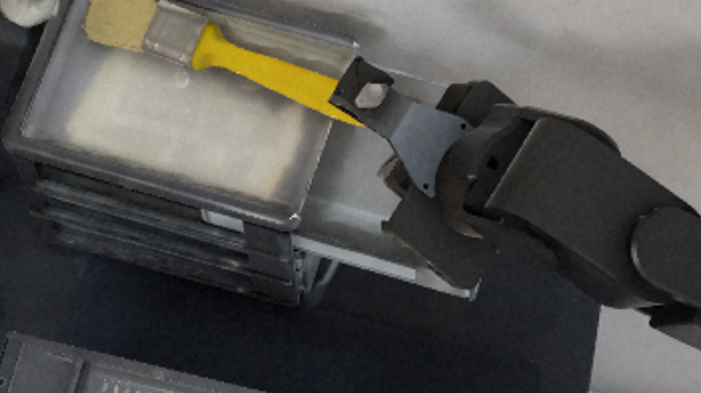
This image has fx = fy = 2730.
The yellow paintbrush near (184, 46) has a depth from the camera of one hundred sixty-three centimetres.
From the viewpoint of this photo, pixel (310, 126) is one hundred sixty-three centimetres away.
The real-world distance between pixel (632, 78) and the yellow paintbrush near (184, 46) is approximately twenty-seven centimetres.
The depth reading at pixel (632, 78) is one hundred sixty-five centimetres.
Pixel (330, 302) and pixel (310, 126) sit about seventeen centimetres from each other.
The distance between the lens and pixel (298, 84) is one hundred sixty-two centimetres.
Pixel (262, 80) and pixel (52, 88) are thirteen centimetres apart.
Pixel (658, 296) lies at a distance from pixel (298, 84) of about thirty centimetres.
